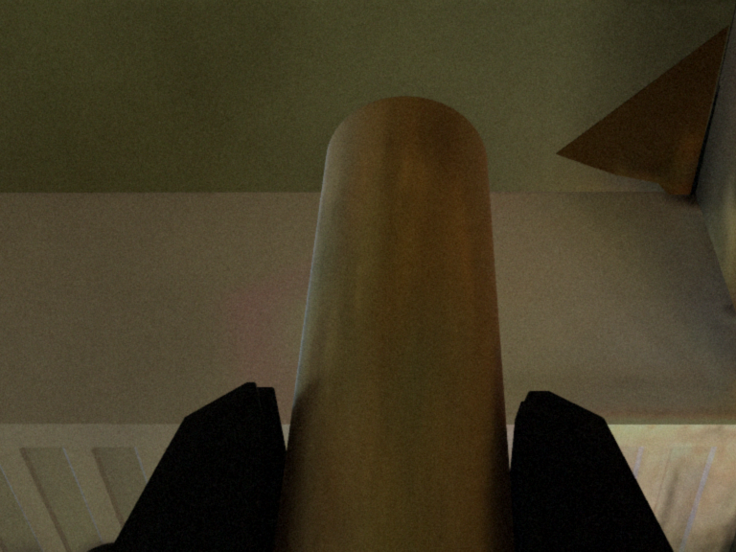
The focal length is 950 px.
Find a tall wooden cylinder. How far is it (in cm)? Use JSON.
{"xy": [399, 341], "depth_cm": 11.9}
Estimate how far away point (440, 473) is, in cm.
10.6
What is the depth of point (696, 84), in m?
0.271
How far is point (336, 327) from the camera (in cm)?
12.4
